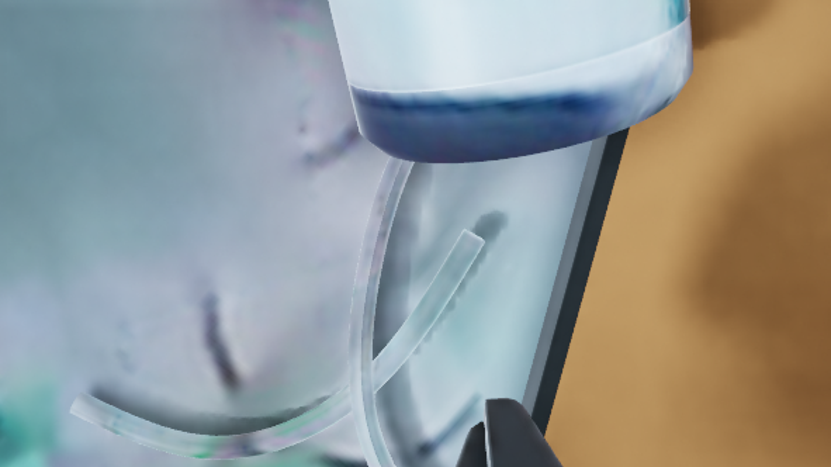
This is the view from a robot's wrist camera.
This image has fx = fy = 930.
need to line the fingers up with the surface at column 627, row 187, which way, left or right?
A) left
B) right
B
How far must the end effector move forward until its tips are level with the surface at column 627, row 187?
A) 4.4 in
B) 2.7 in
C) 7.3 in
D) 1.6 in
D
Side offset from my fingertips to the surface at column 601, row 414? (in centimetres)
Right: 1.5 cm
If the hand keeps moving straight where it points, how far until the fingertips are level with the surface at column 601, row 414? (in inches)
1.0 in
